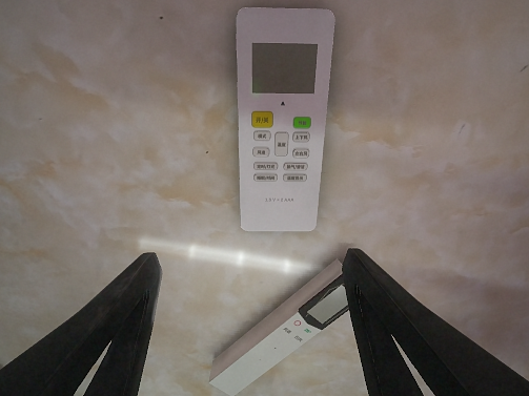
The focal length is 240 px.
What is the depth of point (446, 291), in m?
0.212
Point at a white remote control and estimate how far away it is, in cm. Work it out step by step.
Location: (273, 73)
Edges: (285, 8), (285, 230)
Apparent size = 230 - 8 = 222 px
Physical size: about 13.1 cm
Depth = focal length * physical size / apparent size = 240 * 13.1 / 222 = 14.2 cm
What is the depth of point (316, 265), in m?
0.201
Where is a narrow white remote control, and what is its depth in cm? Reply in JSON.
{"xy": [230, 363], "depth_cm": 20.9}
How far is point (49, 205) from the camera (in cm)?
18.0
